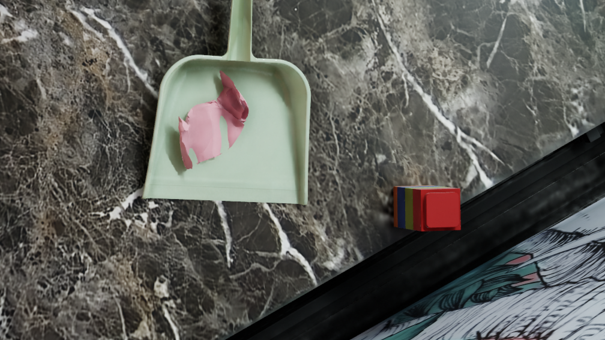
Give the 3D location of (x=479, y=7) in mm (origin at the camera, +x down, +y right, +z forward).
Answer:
(-128, 140, 1978)

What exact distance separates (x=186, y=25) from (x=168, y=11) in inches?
0.68

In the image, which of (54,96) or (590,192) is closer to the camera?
(54,96)

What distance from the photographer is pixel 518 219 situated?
6.703ft

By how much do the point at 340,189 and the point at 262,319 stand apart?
0.477 ft

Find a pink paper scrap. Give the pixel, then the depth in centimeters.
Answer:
(203, 119), 191.5 centimeters

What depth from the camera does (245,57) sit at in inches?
74.95

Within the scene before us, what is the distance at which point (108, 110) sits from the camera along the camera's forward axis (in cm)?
190.0

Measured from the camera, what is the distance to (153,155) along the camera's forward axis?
1893 millimetres

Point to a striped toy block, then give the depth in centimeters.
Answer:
(401, 193), 194.5 centimeters

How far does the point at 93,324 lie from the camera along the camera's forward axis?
1902mm

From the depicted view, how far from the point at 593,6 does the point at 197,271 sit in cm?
38.5

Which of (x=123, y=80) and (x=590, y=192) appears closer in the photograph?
(x=123, y=80)

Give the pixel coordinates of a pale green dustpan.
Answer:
(279, 139)

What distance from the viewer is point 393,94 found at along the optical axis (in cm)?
196.2

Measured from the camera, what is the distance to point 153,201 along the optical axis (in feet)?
6.27

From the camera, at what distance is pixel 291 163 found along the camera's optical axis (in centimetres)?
193.9

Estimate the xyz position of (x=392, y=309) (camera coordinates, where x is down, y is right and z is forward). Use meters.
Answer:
(0.112, 0.073, 2.016)

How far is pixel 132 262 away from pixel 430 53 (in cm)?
28.7
